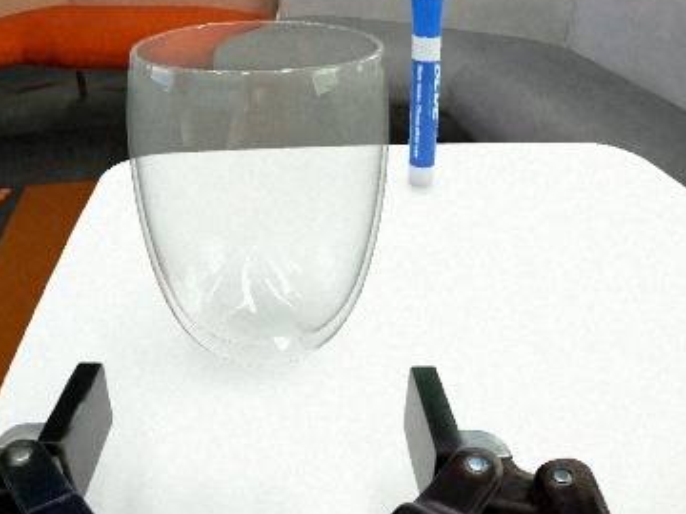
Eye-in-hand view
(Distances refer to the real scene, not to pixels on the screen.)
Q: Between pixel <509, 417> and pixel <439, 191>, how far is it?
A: 184 millimetres.
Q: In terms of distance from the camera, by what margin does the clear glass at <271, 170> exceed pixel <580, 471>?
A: 40 millimetres.
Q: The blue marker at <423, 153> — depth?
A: 351 millimetres.
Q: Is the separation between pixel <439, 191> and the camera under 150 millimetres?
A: No.
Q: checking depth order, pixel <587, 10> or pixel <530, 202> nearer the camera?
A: Pixel <530, 202>.
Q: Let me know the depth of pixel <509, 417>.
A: 207 millimetres.
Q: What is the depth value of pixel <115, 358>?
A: 222 millimetres.
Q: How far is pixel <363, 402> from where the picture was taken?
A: 212 millimetres.
